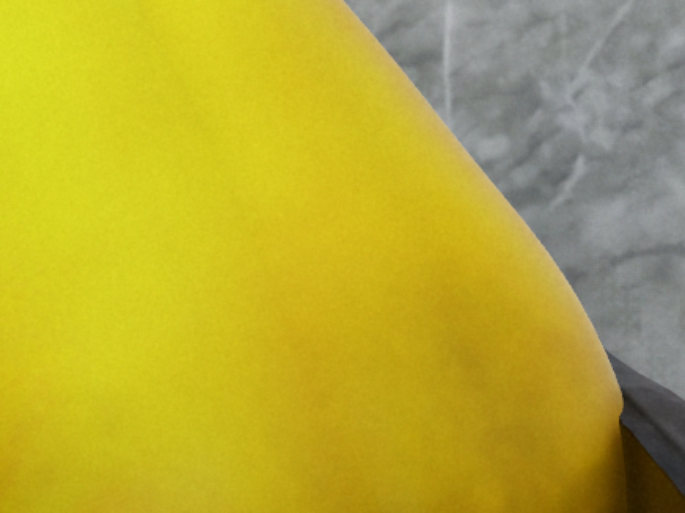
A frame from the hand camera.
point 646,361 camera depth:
389 millimeters
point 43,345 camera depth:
104 millimeters
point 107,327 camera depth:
104 millimeters
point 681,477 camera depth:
106 millimeters
